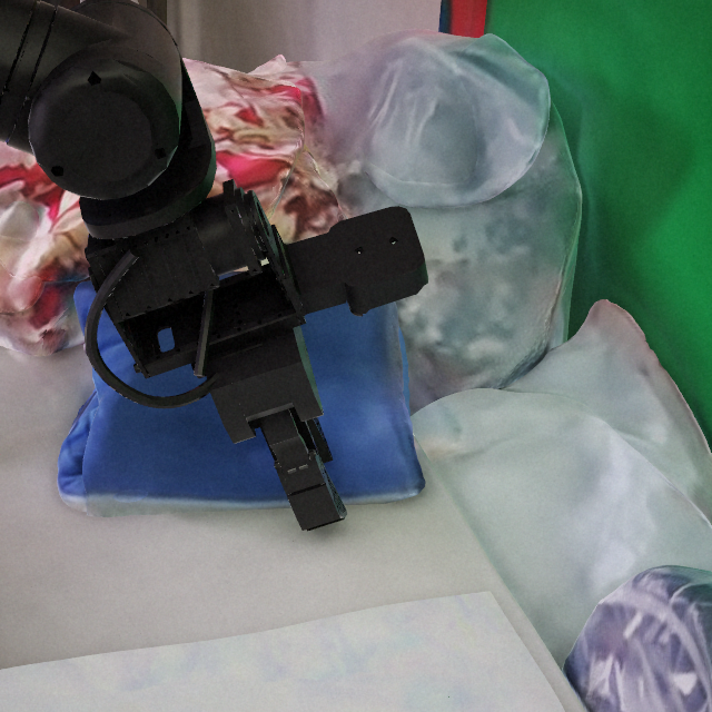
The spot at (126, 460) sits 1.29 m from the camera.
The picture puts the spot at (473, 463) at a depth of 1.39 m.
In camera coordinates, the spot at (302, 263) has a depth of 1.14 m.
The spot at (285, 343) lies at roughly 1.14 m from the camera.
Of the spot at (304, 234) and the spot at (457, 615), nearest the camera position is the spot at (457, 615).
